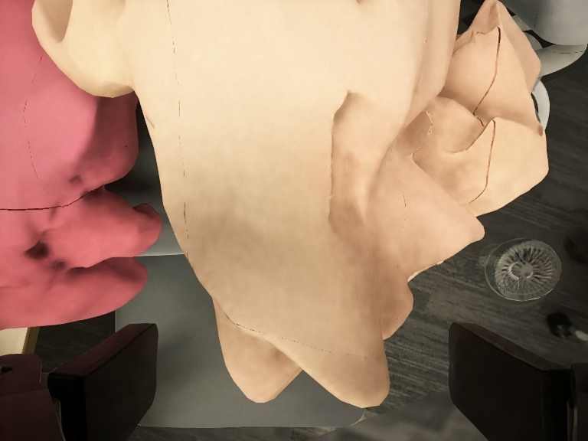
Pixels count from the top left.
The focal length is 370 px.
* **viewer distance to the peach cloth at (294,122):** 83 millimetres
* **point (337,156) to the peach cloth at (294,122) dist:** 13 millimetres
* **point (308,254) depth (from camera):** 83 millimetres
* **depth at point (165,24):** 88 millimetres
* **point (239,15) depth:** 85 millimetres
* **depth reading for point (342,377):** 82 millimetres
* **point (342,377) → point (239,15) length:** 86 millimetres
